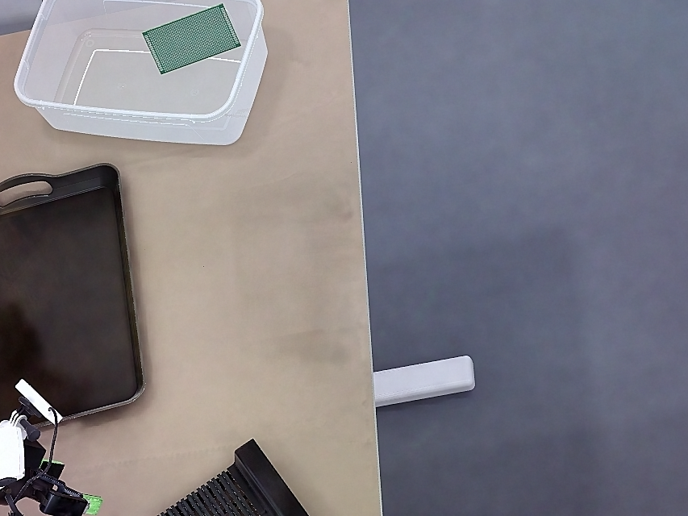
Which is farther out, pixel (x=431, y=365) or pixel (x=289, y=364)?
pixel (x=431, y=365)
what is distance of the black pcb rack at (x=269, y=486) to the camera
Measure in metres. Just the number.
4.21
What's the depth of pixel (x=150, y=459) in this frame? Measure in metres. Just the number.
4.34
